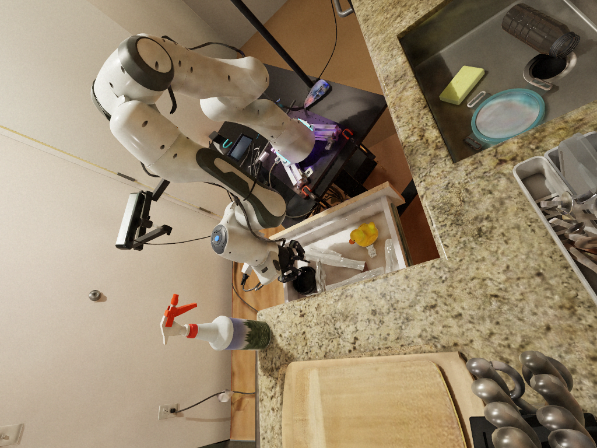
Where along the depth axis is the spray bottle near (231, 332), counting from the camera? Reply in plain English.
I'd estimate 29.0 inches.
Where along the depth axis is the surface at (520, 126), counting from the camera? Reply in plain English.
I'd estimate 29.0 inches.
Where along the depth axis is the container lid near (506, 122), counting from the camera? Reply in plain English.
I'd estimate 30.0 inches.
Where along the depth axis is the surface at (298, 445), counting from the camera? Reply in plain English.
I'd estimate 25.6 inches.
